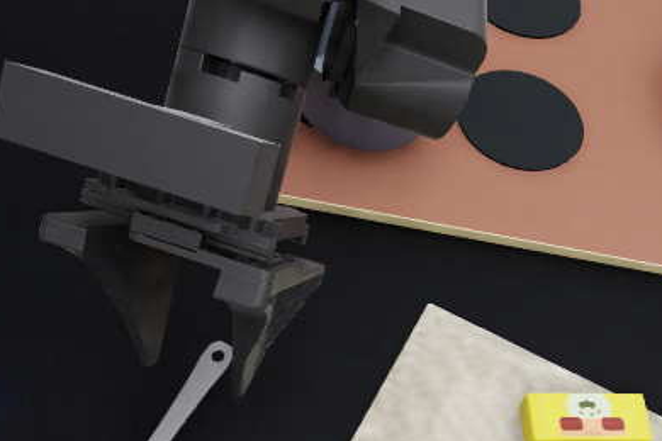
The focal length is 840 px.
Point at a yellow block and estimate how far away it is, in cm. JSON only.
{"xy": [620, 431], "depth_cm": 53.2}
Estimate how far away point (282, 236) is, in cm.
37.2
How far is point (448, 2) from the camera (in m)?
0.35
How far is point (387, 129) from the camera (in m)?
0.59
